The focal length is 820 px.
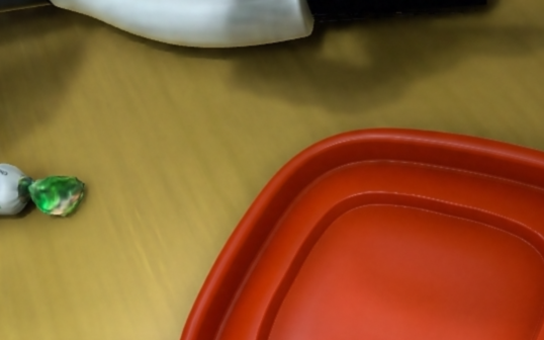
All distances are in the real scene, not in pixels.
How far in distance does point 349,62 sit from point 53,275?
0.417ft

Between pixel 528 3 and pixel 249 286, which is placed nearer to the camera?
pixel 249 286

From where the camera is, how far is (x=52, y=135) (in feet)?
1.06

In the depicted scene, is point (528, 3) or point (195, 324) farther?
point (528, 3)

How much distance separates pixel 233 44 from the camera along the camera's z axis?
0.996 ft

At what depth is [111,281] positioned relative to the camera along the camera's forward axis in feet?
0.88

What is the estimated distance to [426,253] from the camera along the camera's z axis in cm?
22.9

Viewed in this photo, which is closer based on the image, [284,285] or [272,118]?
[284,285]

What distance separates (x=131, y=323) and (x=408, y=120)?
4.27 inches

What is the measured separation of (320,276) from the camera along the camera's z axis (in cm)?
23.4

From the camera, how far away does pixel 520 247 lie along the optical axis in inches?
8.72

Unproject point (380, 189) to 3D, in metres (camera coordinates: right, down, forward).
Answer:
(0.031, 0.006, 0.243)

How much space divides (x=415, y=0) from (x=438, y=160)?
2.61 inches

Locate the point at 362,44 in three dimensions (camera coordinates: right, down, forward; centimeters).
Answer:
(3.1, -4.4, 29.7)

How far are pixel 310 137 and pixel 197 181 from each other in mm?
41

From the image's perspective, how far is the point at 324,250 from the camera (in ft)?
0.79

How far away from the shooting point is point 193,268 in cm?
26.0
